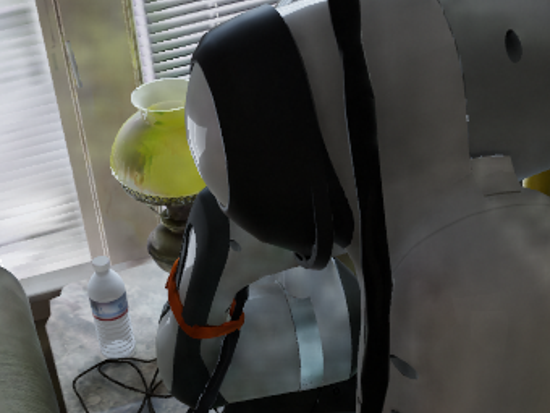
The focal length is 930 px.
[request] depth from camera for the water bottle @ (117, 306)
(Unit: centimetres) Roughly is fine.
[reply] 152 cm.
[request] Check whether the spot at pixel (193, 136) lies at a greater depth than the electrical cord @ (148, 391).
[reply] No.
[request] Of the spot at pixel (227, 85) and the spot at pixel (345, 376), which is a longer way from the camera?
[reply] The spot at pixel (345, 376).
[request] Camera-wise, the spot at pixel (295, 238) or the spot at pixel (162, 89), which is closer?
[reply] The spot at pixel (295, 238).
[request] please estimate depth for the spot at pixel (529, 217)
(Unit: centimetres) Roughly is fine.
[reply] 40 cm.
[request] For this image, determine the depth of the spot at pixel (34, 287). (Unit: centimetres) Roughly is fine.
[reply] 185 cm.
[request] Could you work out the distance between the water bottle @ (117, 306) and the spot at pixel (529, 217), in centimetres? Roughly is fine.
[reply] 119 cm.
